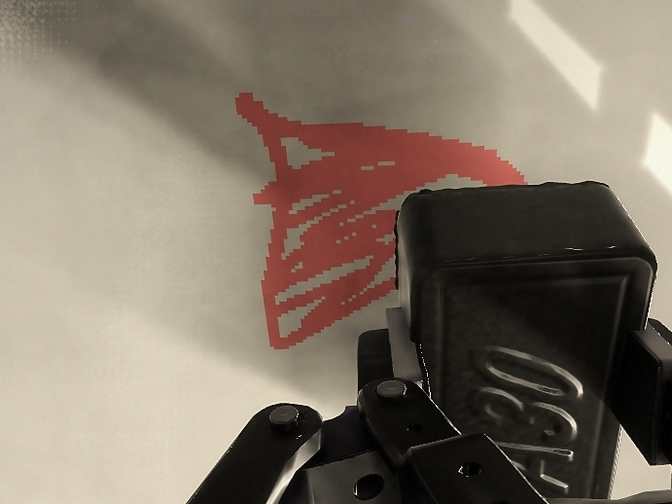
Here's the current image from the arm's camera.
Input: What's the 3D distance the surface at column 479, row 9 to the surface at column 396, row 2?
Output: 21 mm.
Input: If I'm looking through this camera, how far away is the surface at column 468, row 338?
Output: 141 mm.
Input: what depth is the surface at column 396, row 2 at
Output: 169 mm.
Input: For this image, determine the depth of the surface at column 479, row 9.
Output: 169 mm.
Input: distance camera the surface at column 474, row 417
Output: 153 mm.
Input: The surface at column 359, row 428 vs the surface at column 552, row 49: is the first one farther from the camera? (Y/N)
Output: N.
